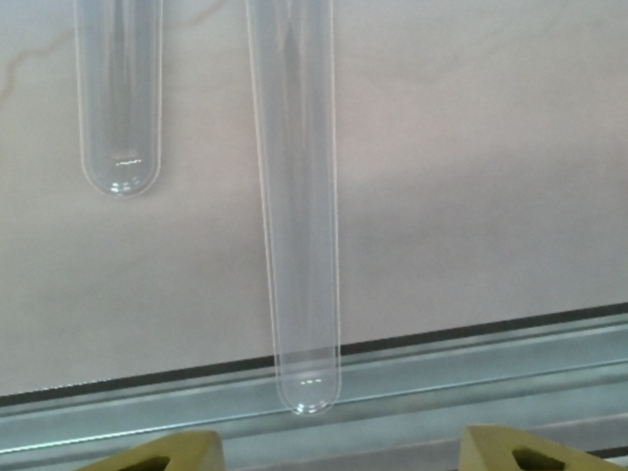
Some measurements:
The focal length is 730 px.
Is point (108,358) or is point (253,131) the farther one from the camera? point (108,358)
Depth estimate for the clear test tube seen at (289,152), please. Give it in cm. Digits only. 11.9
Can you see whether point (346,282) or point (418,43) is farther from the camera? point (346,282)
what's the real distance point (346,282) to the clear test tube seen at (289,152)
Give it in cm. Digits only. 3.8
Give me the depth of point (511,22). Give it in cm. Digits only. 12.2
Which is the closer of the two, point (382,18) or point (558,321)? point (382,18)
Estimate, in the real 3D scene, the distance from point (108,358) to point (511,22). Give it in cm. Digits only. 10.4
